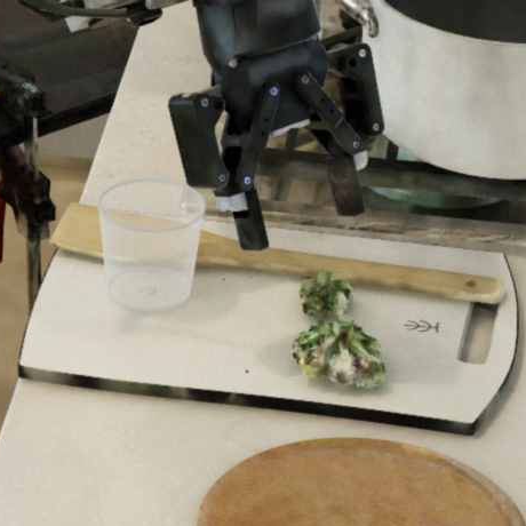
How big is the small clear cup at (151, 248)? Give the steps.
Actual span ≈ 8.9 cm
Edge pixels: (151, 178), (151, 310)
Span in the image = 310 − 178 = 132 px
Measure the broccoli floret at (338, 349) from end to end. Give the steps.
Actual span ≈ 5.5 cm
Edge pixels: (292, 347), (381, 352)
Span in the image = √((381 − 292)² + (352 − 347)²) = 89 px
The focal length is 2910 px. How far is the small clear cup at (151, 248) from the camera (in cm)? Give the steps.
Depth = focal length × actual span / span in the image = 2910 × 8.9 / 132 = 196.2 cm
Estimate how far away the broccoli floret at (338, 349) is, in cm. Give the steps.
Depth = focal length × actual span / span in the image = 2910 × 5.5 / 89 = 179.8 cm
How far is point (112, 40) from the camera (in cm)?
268.9
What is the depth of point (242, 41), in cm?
175.5
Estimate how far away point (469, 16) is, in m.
2.086
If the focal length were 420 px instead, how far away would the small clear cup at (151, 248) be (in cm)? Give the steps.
Depth = focal length × actual span / span in the image = 420 × 8.9 / 132 = 28.3 cm
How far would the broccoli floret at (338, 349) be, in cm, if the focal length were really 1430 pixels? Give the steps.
Depth = focal length × actual span / span in the image = 1430 × 5.5 / 89 = 88.4 cm
